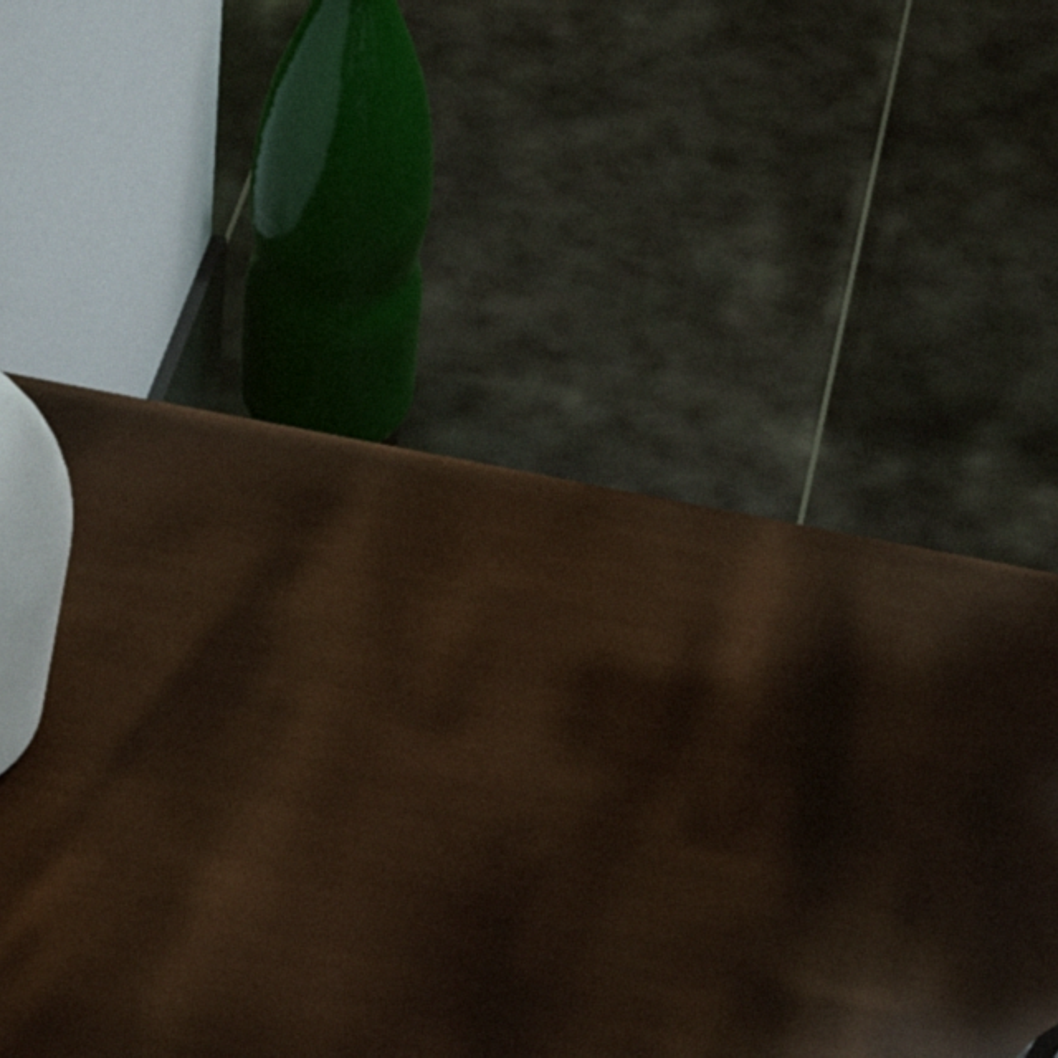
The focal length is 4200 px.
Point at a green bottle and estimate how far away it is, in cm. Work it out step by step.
Pixel: (338, 222)
Edge pixels: (249, 209), (427, 225)
Span in the image = sqrt((427 - 249)**2 + (225 - 209)**2) = 179 px
Physical span ~ 9.9 cm
Depth = focal length * physical span / span in the image = 4200 * 9.9 / 179 = 232.3 cm
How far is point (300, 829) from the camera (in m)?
1.080
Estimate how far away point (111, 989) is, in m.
1.037
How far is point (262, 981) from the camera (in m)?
1.042
